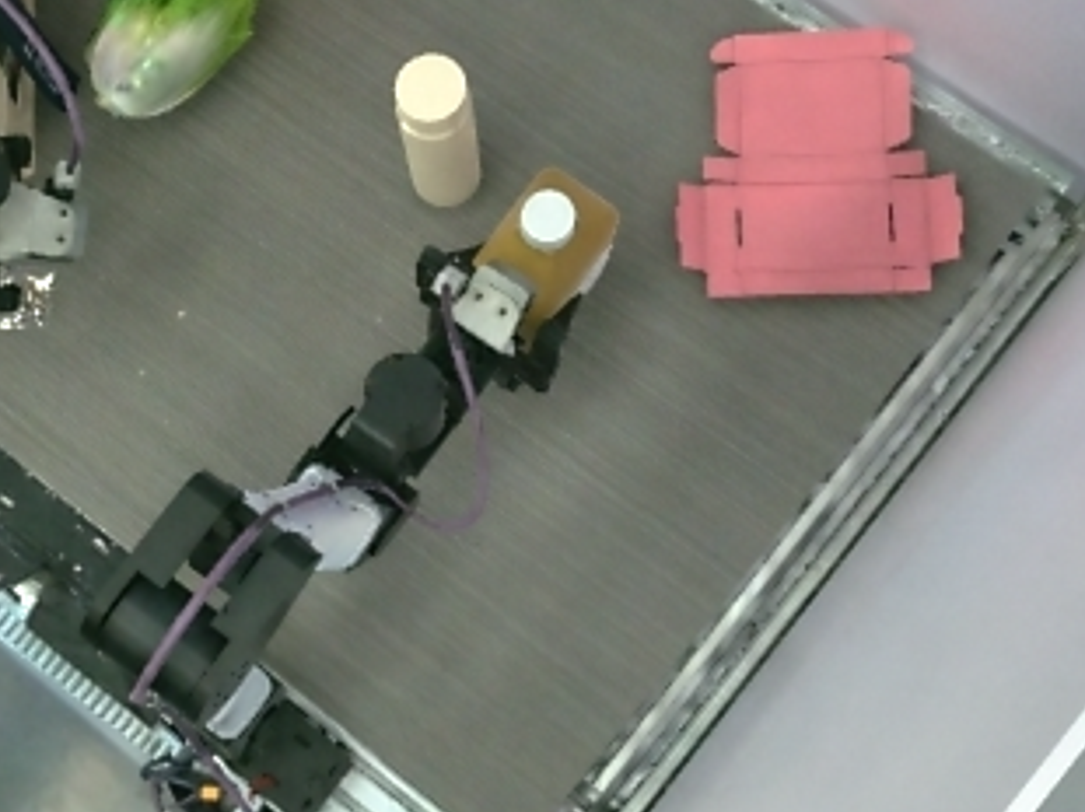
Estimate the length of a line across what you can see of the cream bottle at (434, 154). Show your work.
True size ≈ 5.9 cm
Endpoints: (406, 158), (479, 148)
Apparent size = sqrt((479 - 406)^2 + (158 - 148)^2) = 74 px
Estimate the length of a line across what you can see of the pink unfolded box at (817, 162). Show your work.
True size ≈ 22.6 cm
Endpoints: (814, 31), (820, 293)
Apparent size = sqrt((820 - 814)^2 + (293 - 31)^2) = 262 px
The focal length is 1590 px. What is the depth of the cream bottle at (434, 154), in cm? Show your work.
Depth = focal length * true size / apparent size = 1590 * 5.9 / 74 = 126.8 cm
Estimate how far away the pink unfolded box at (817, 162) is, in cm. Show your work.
Depth = focal length * true size / apparent size = 1590 * 22.6 / 262 = 137.2 cm
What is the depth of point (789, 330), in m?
1.323
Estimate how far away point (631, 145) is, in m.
1.366
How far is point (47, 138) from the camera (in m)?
1.445
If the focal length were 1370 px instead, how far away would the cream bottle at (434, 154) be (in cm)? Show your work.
Depth = focal length * true size / apparent size = 1370 * 5.9 / 74 = 109.2 cm
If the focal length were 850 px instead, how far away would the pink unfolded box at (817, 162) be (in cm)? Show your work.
Depth = focal length * true size / apparent size = 850 * 22.6 / 262 = 73.3 cm
